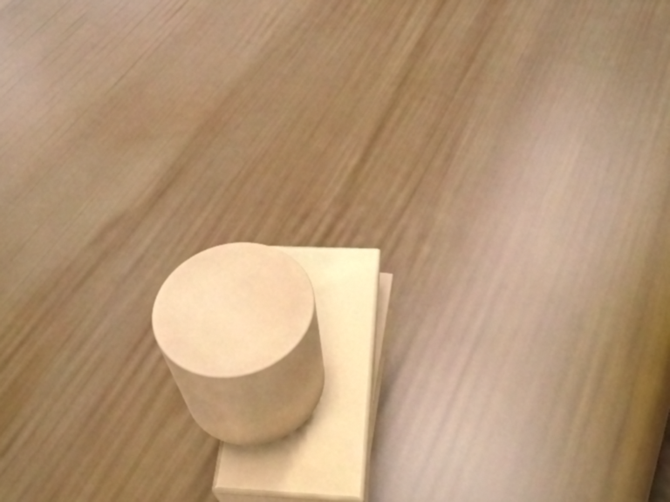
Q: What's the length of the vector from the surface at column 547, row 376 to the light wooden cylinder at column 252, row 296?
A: 117 millimeters
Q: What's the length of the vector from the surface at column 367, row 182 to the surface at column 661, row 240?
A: 100 millimeters
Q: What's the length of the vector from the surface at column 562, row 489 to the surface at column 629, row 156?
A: 127 millimeters
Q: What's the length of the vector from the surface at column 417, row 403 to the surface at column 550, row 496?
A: 43 millimeters
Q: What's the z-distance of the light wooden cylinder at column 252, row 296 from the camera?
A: 140 millimeters
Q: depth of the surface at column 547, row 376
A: 223 millimeters
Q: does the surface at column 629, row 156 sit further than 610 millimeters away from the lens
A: Nope
